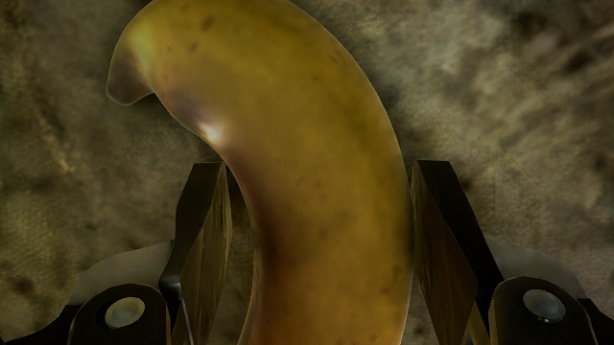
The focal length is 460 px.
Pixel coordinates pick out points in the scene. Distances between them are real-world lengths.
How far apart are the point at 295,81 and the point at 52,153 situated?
7.4cm

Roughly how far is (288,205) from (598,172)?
78mm

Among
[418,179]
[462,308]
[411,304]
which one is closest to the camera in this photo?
[462,308]

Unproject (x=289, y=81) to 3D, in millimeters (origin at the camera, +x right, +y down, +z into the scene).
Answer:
(-3, -15, 76)

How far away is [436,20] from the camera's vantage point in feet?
0.336

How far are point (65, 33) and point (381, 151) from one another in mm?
81

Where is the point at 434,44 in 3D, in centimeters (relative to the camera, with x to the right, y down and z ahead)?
(2.9, -2.9, 10.4)

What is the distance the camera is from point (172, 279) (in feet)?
0.219

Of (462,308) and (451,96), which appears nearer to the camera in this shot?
(462,308)

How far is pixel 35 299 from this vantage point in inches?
4.87

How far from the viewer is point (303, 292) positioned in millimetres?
82

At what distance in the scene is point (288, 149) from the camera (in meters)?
0.077

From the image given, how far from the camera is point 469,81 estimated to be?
0.105m

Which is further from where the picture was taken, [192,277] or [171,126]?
[171,126]

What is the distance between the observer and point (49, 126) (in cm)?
11.3

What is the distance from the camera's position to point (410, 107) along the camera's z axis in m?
0.107

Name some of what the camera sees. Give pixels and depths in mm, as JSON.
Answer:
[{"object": "banana", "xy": [304, 225], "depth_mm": 79}]
